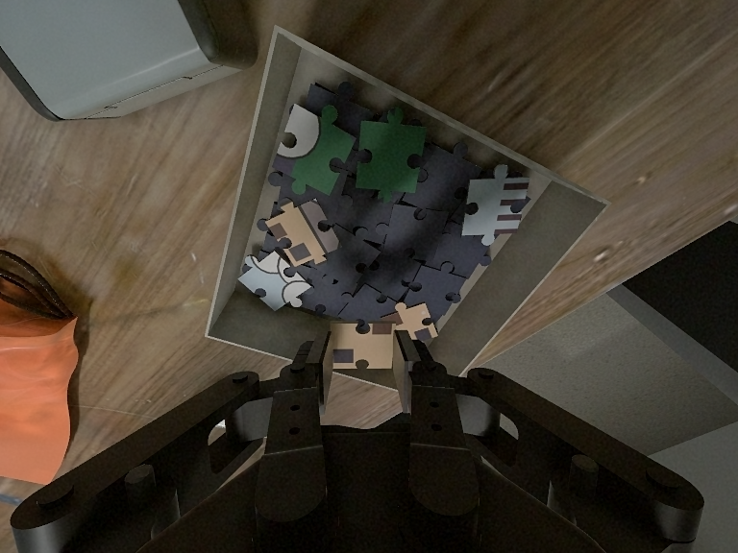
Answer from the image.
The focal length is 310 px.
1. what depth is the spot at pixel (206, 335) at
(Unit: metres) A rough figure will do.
0.17
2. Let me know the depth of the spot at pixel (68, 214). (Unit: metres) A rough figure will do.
0.18
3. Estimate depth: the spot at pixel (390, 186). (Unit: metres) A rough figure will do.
0.16
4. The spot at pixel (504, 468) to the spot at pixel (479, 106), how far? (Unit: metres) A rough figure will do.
0.16
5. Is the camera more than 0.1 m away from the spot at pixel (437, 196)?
yes
